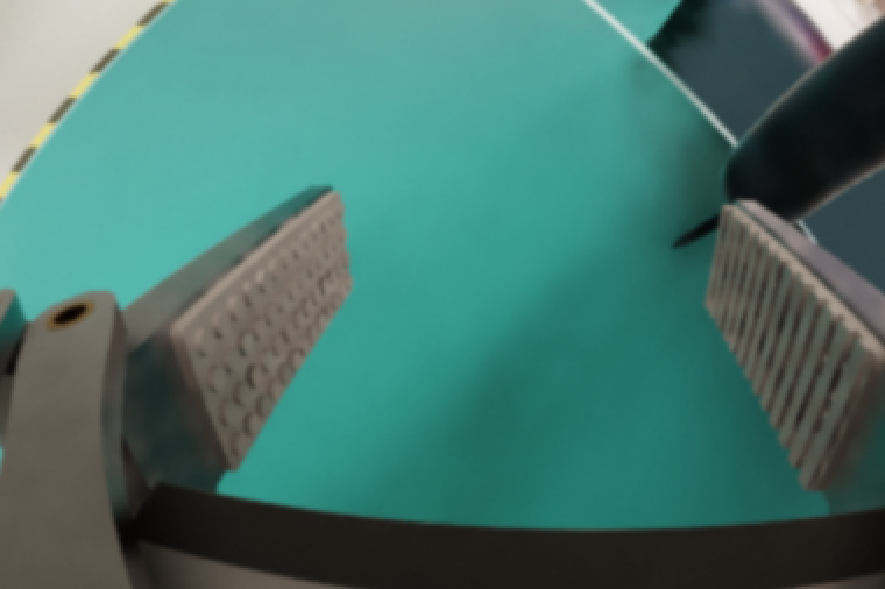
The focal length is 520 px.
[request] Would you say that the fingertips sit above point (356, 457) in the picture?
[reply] Yes.
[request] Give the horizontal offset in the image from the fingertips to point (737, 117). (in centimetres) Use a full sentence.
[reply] For the fingers to line up with point (737, 117), the hand should shift 8.4 cm right.
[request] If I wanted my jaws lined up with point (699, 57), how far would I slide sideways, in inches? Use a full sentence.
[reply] For the fingers to line up with point (699, 57), the hand should shift 2.6 in right.
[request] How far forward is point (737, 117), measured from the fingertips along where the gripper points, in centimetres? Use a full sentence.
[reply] Only counting the approach direction, point (737, 117) is forward of the fingertip plane by 10.8 cm.
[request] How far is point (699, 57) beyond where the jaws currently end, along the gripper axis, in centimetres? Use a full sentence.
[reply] Looking down the gripper's axis, the fingertips are behind point (699, 57) by 10.8 cm.
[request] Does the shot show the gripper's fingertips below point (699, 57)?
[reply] Yes.
